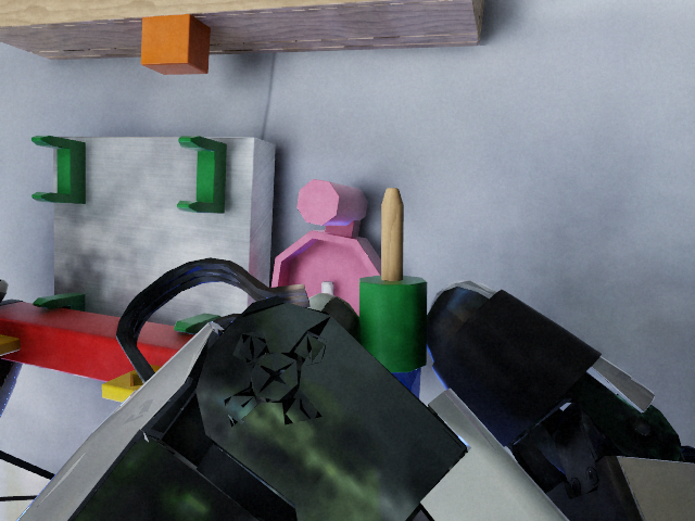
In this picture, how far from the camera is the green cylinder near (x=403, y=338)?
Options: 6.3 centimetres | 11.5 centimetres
11.5 centimetres
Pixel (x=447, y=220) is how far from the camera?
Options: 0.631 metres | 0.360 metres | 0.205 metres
0.205 metres
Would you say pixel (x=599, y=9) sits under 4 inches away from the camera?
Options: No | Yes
No
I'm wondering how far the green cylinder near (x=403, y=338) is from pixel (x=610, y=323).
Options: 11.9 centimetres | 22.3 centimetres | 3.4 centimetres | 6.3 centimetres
11.9 centimetres
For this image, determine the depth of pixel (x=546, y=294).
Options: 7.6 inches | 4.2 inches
7.6 inches
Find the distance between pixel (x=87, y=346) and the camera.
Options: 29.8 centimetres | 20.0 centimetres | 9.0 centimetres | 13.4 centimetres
20.0 centimetres
